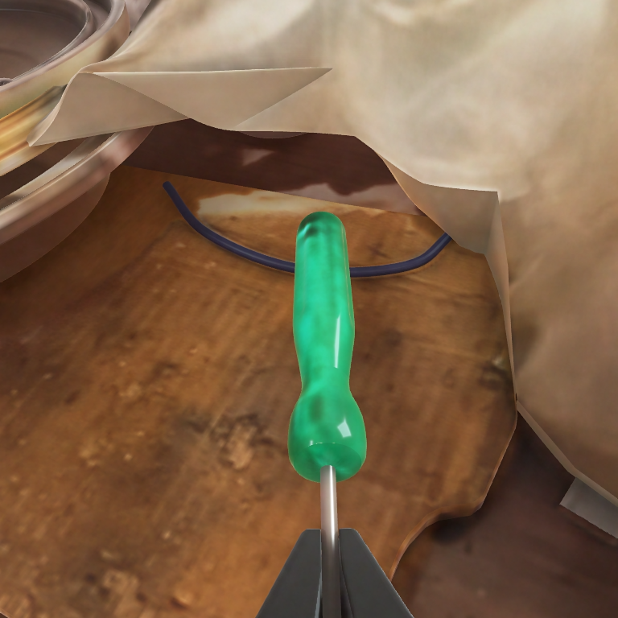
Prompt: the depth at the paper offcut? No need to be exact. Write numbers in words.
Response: Eighteen centimetres.

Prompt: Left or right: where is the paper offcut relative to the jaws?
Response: Right.

